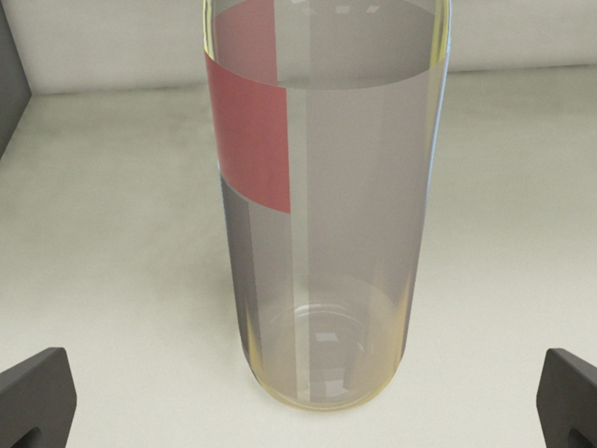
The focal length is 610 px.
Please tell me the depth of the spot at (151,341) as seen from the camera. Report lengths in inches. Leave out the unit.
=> 8.7
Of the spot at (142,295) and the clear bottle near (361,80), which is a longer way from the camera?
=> spot at (142,295)
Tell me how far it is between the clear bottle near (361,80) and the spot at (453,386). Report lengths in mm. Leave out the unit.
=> 126
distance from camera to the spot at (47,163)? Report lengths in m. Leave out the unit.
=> 0.308
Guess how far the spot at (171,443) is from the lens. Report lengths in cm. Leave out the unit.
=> 18.9
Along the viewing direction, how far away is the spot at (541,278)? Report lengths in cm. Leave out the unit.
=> 23.9
